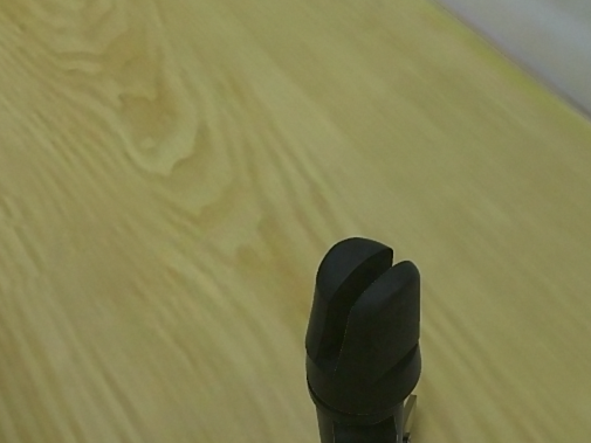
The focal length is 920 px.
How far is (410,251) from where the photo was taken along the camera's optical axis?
427 mm

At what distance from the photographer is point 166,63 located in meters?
0.538

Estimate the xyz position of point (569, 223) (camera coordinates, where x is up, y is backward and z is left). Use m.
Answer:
(-0.001, -0.430, -0.130)

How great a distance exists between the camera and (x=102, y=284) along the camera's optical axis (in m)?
0.430

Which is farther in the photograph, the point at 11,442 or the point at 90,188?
the point at 90,188

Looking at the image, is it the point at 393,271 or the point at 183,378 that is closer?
the point at 393,271

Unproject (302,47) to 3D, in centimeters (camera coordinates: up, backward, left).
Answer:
(10.3, -53.8, -0.4)

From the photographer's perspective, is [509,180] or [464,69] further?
[464,69]

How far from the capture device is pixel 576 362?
37.9 centimetres

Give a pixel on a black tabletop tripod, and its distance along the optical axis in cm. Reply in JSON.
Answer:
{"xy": [348, 300], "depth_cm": 17.7}

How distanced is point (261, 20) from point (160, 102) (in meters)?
0.090

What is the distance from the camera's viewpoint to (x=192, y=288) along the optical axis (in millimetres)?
424

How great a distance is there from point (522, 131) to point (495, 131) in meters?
0.014

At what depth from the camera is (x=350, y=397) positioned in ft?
0.600

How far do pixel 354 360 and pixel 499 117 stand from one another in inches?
13.14

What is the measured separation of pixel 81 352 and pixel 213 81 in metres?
0.187

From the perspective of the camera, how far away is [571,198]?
0.440 meters

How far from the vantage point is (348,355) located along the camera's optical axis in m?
0.175
